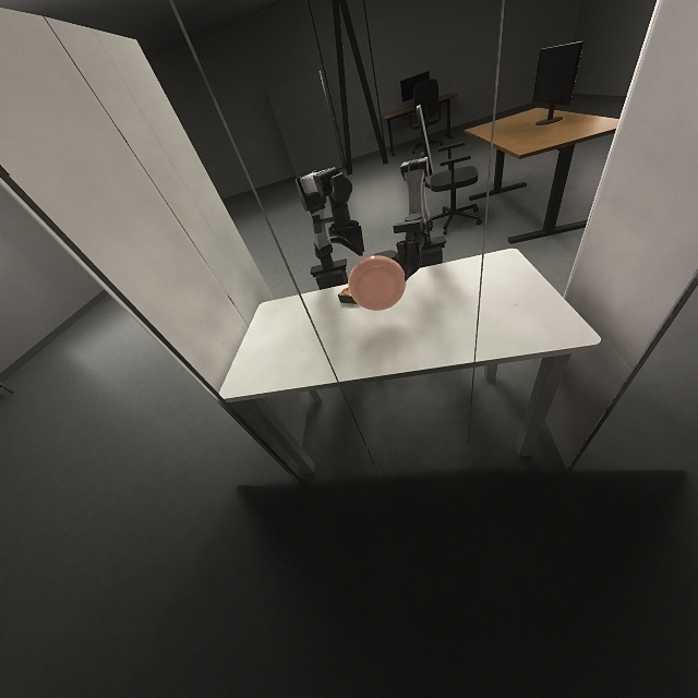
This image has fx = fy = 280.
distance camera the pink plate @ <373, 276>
35.7 inches.
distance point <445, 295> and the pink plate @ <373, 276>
13.0 inches.
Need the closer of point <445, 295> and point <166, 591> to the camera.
Point <445, 295>.
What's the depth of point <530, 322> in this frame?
33.7 inches.
